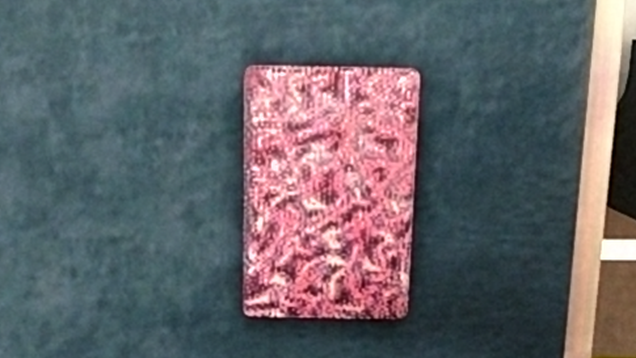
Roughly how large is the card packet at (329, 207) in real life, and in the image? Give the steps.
Physical size ~ 8.7 cm
Opposite edges: (327, 317), (332, 66)
Apparent size = sqrt((332 - 327)**2 + (317 - 66)**2) = 251 px
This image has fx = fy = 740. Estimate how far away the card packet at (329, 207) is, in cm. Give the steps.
Depth = focal length * physical size / apparent size = 740 * 8.7 / 251 = 25.6 cm
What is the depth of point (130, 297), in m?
0.269
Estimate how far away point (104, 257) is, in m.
0.266
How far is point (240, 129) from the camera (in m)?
0.257
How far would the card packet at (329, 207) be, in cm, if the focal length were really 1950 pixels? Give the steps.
Depth = focal length * physical size / apparent size = 1950 * 8.7 / 251 = 67.6 cm
